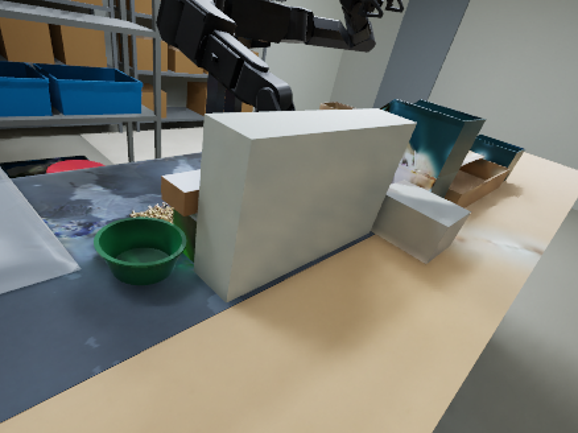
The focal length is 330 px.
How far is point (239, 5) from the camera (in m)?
1.053
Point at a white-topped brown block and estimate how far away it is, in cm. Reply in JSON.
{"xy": [182, 201], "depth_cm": 40.5}
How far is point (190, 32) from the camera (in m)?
0.693
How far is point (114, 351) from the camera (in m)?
0.353
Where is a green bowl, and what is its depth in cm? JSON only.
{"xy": [119, 244], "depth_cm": 47.3}
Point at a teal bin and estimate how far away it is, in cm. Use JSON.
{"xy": [487, 147], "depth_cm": 112.6}
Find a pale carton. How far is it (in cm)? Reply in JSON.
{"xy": [424, 217], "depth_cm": 59.8}
